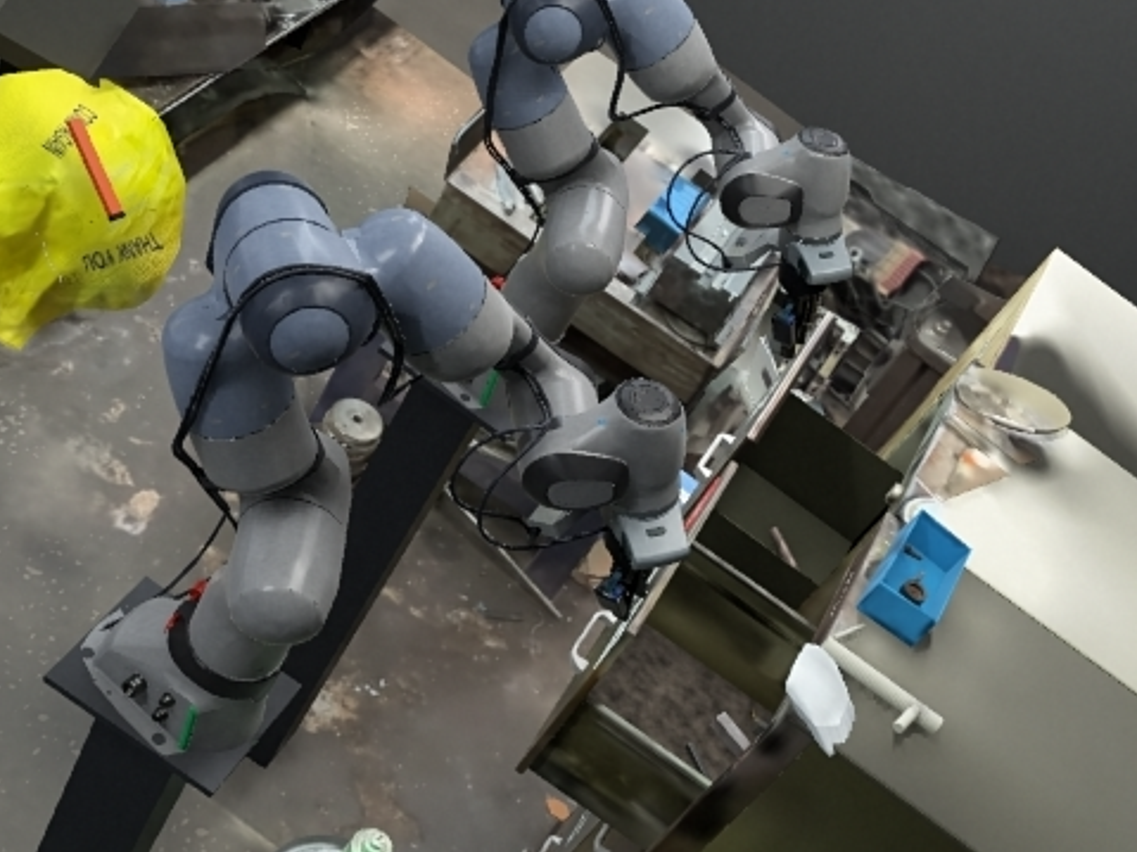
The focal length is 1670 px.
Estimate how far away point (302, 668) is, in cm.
299.9
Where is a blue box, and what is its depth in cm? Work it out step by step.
Position in the image: (938, 556)
Edges: (883, 558), (949, 596)
Span in the image = sqrt((949 - 883)^2 + (596 - 558)^2) = 76 px
True span: about 9.2 cm
Depth = focal length * true span / span in the image = 1670 * 9.2 / 76 = 202.2 cm
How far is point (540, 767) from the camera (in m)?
2.129
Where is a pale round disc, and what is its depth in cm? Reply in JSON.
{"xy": [988, 395], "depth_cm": 242.5}
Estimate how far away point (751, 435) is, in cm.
224.6
